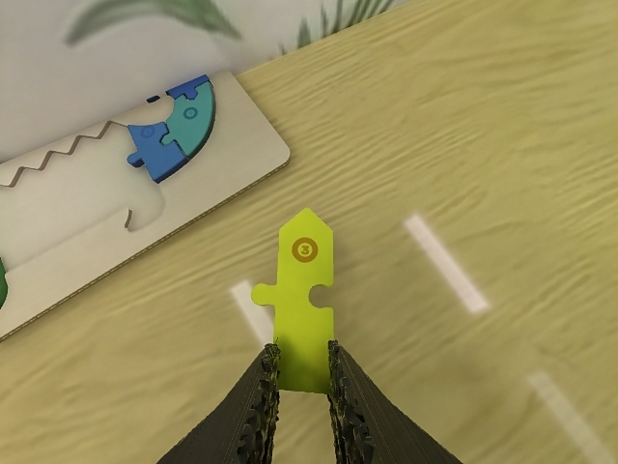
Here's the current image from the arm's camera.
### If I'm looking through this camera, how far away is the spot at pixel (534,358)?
The spot at pixel (534,358) sits about 14.1 centimeters away.

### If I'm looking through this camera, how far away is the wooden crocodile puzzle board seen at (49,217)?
The wooden crocodile puzzle board seen at (49,217) sits about 17.2 centimeters away.

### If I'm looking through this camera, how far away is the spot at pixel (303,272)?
The spot at pixel (303,272) sits about 9.9 centimeters away.

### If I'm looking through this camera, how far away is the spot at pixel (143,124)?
The spot at pixel (143,124) sits about 18.5 centimeters away.

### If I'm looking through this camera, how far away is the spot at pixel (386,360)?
The spot at pixel (386,360) sits about 14.3 centimeters away.

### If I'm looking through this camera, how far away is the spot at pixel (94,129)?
The spot at pixel (94,129) sits about 18.5 centimeters away.

